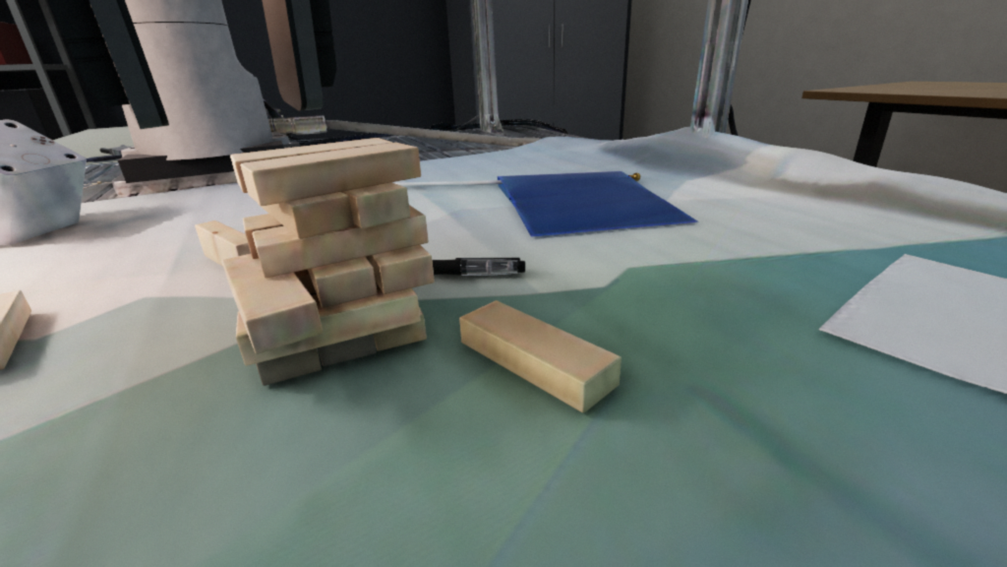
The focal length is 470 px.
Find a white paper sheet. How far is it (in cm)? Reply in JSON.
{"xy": [969, 307], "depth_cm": 24.1}
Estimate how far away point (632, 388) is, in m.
0.197
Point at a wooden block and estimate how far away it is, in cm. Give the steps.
Location: (346, 175)
Edge pixels: (245, 185), (419, 161)
Apparent span = sqrt((419 - 245)^2 + (185 - 161)^2) = 176 px
Real span ≈ 7.7 cm
Distance from the camera = focal length * real span / apparent span = 470 * 7.7 / 176 = 20.6 cm
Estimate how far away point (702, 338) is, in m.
0.230
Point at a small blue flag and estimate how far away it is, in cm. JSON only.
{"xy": [602, 198], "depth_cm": 45.0}
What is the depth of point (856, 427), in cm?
17.2
